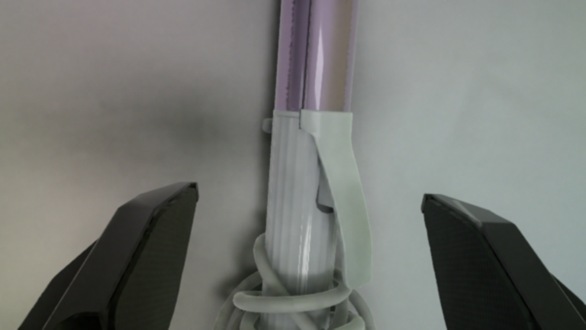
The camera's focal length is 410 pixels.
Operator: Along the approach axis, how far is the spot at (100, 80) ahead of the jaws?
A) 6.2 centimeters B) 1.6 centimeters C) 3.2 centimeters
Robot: A
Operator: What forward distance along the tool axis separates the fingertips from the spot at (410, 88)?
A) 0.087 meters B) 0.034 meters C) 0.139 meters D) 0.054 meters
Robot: A
